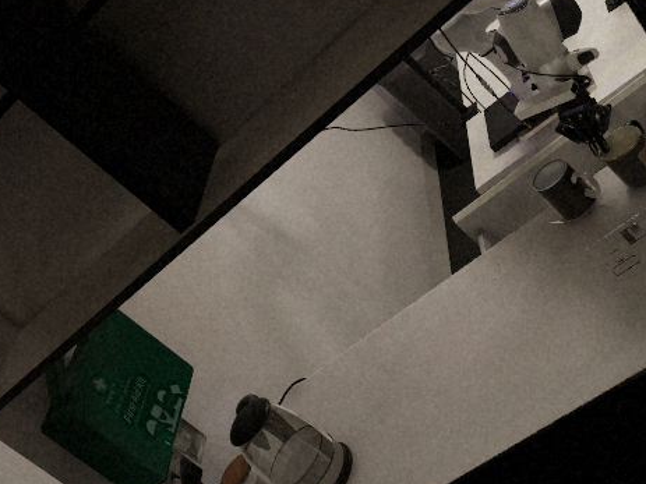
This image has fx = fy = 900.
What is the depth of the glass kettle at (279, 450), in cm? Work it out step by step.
Physical size ≈ 15.0 cm
Endpoints: (260, 477), (305, 417)
Size in pixels = √((305 - 260)² + (477 - 417)²) = 75 px
Distance = focal length · physical size / size in pixels = 900 · 15.0 / 75 = 180.0 cm
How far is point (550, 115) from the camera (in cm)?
253.5
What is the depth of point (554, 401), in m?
1.55
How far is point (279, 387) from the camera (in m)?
2.44
